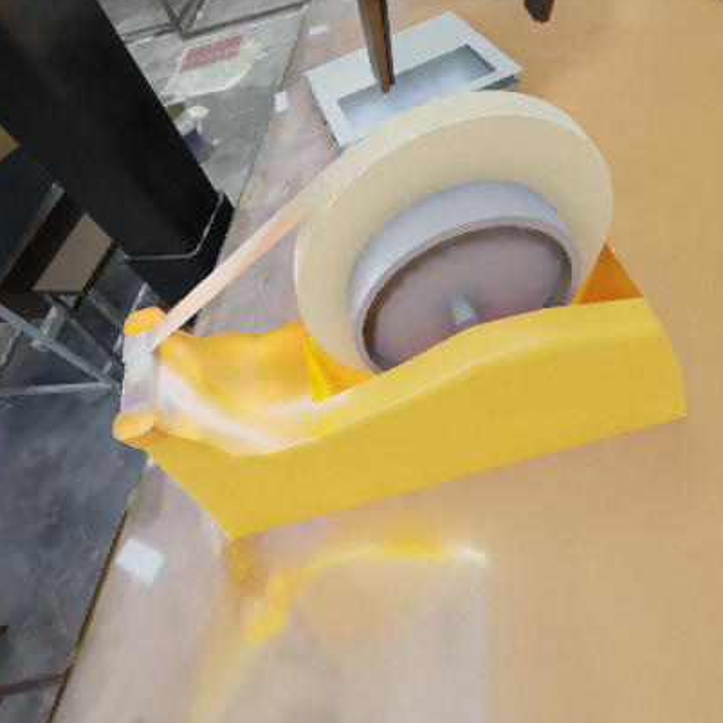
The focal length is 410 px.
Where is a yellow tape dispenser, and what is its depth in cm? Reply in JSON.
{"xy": [603, 372], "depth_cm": 14.3}
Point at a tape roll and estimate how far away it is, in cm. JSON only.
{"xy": [473, 251], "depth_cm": 12.1}
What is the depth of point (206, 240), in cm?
67.2
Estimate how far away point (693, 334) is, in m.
0.192
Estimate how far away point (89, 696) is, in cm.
17.9
